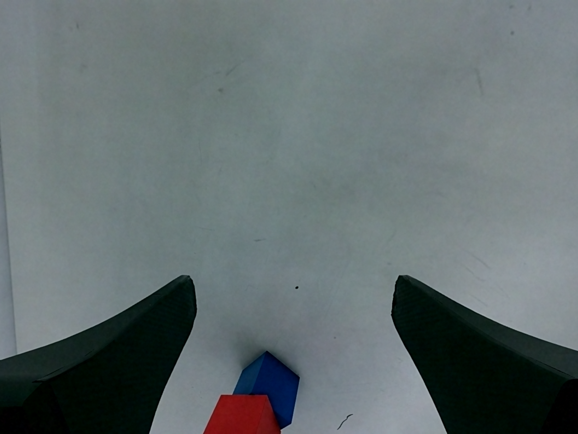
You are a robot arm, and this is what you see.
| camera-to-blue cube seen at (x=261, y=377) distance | 26.2 cm |
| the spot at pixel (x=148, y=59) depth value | 20.7 cm |
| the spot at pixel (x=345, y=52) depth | 17.9 cm |
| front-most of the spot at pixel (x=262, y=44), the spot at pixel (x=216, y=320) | the spot at pixel (x=262, y=44) |
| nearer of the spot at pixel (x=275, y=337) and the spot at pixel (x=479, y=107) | the spot at pixel (x=479, y=107) |
